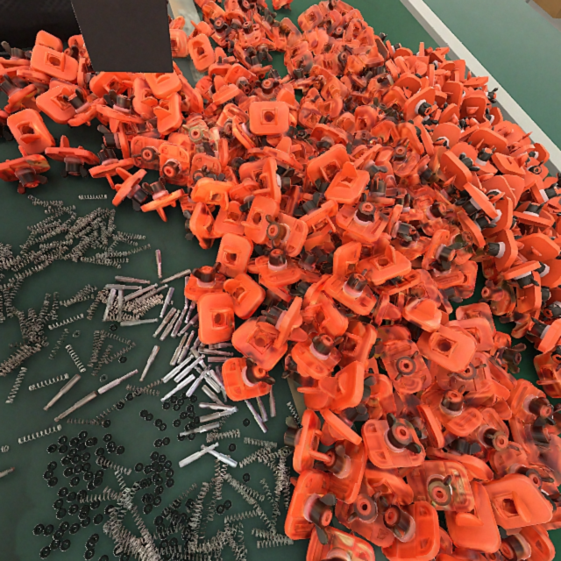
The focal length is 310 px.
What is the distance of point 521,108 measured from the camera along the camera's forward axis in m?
0.467

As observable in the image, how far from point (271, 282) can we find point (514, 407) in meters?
0.206

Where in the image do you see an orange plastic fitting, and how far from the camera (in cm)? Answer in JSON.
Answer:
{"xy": [78, 159], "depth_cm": 26.4}

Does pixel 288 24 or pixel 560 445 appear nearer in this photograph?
pixel 560 445

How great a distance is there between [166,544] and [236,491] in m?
0.045

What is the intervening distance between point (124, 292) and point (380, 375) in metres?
0.196

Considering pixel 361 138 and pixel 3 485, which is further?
pixel 361 138

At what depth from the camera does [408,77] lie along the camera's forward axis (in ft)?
1.076

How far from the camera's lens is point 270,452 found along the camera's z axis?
200 millimetres

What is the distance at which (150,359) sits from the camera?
21.3 centimetres

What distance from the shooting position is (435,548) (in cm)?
15.9

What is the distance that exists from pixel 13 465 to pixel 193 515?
0.108 meters

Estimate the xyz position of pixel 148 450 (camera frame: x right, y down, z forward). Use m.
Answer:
(-0.083, 0.107, 0.192)

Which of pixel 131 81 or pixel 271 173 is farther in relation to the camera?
pixel 131 81

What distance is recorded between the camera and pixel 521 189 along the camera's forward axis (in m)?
0.301

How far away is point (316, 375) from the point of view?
0.188m

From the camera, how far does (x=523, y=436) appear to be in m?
0.227

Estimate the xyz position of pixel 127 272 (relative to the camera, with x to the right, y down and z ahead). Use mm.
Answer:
(-121, -7, 242)
